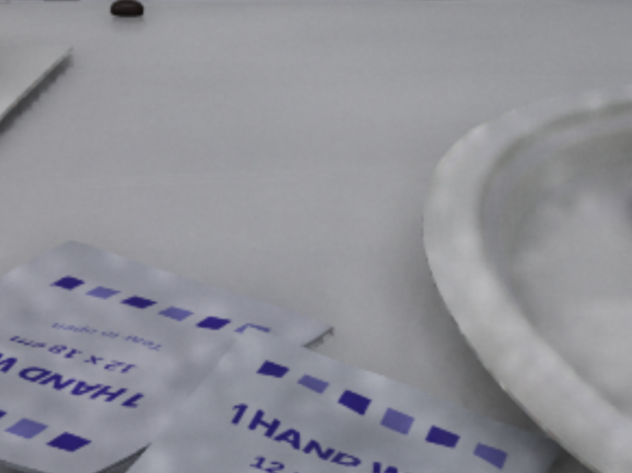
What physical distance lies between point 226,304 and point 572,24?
0.18 meters

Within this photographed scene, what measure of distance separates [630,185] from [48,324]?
128mm

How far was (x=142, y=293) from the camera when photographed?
0.17 meters

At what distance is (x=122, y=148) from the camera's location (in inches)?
8.78

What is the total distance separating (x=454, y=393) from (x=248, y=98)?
117mm

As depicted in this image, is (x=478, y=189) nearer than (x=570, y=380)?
No

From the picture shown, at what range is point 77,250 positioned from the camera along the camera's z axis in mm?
183

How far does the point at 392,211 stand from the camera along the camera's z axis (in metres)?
0.20

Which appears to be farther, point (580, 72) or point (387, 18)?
point (387, 18)

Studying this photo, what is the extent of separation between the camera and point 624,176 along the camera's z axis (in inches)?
8.51

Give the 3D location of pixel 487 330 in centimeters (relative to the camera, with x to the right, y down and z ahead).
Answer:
(2.5, 1.4, 14.6)

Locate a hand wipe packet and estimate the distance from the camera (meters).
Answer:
[44,380], 0.152 meters

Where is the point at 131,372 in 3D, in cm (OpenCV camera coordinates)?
(-3.0, 2.2, 15.4)

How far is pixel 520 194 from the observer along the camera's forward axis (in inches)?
7.72

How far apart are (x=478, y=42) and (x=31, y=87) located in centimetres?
13.5

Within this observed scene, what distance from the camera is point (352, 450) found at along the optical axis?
14.4 centimetres

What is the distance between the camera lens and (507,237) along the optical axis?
0.18 m

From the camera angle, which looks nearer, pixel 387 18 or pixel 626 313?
pixel 626 313
